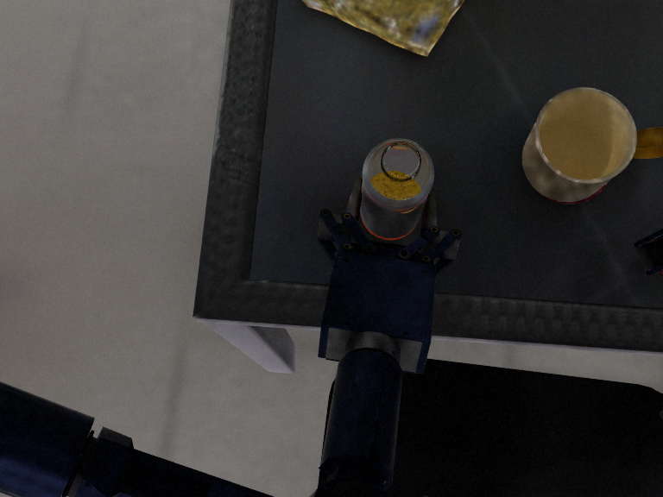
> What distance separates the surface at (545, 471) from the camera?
About 1.127 meters
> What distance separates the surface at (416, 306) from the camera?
About 0.637 meters
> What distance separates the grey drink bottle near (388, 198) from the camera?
About 0.682 meters
